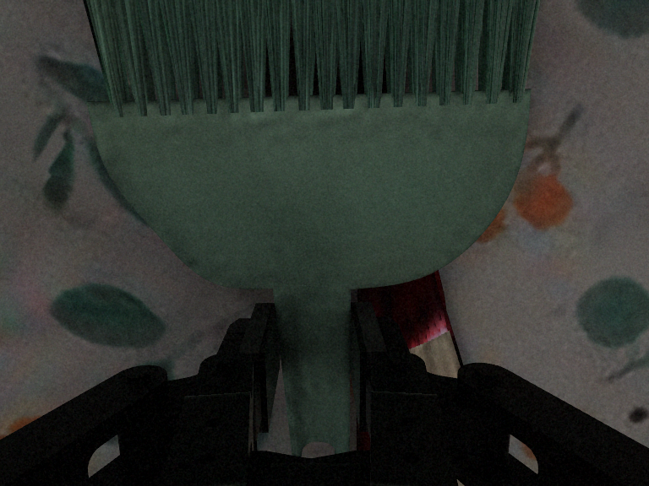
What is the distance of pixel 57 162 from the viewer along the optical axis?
0.190 meters

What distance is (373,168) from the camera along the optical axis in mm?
137

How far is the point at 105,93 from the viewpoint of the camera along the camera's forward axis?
7.24 inches

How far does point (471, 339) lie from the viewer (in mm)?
211

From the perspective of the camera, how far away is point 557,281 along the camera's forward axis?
0.206 m

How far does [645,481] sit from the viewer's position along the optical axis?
0.253 feet

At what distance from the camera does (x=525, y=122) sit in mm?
134

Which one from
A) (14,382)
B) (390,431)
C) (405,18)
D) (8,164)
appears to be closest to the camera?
(390,431)

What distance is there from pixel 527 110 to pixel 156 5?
99 mm

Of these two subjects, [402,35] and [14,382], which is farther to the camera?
[14,382]

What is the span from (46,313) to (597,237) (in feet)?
0.742

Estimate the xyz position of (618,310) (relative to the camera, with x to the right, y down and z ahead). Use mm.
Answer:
(121, 28, 209)

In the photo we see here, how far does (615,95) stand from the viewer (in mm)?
188

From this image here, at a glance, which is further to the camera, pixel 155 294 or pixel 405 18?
pixel 155 294

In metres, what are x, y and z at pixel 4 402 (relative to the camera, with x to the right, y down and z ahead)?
(-0.140, 0.070, 0.215)

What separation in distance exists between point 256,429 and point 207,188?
65 millimetres

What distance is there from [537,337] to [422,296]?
57 millimetres
